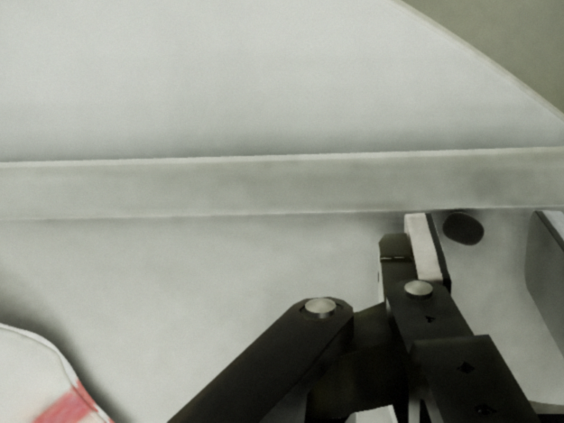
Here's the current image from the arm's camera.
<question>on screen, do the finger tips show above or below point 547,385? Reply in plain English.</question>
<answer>In the camera image, the finger tips are above point 547,385.</answer>
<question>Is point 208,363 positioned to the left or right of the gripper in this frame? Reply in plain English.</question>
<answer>Relative to the end effector, point 208,363 falls on the left.</answer>
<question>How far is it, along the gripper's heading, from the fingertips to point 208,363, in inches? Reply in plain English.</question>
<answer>Measured along the approach axis, the fingertips are short of point 208,363 by 0.4 in.</answer>
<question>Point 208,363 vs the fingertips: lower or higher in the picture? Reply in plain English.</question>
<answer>In the picture, point 208,363 appears lower than the fingertips.</answer>
